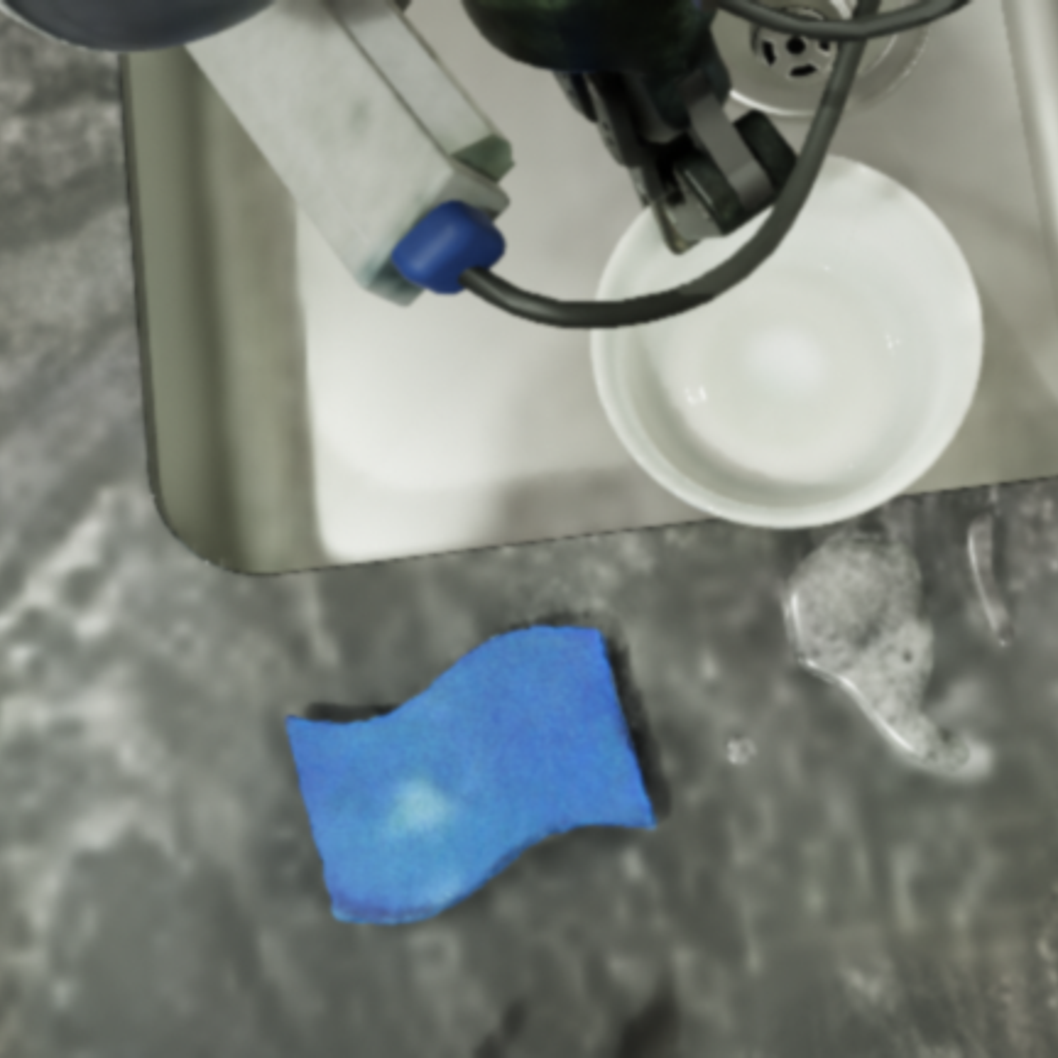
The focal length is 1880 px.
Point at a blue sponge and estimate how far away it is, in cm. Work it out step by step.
Pixel: (574, 762)
Endpoints: (313, 834), (624, 714)
Apparent span = sqrt((624 - 313)**2 + (834 - 714)**2) = 333 px
Actual span ~ 10.9 cm
Depth = focal length * actual span / apparent span = 1880 * 10.9 / 333 = 61.5 cm
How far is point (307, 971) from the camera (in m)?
0.627
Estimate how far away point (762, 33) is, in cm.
90.2
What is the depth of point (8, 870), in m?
0.639
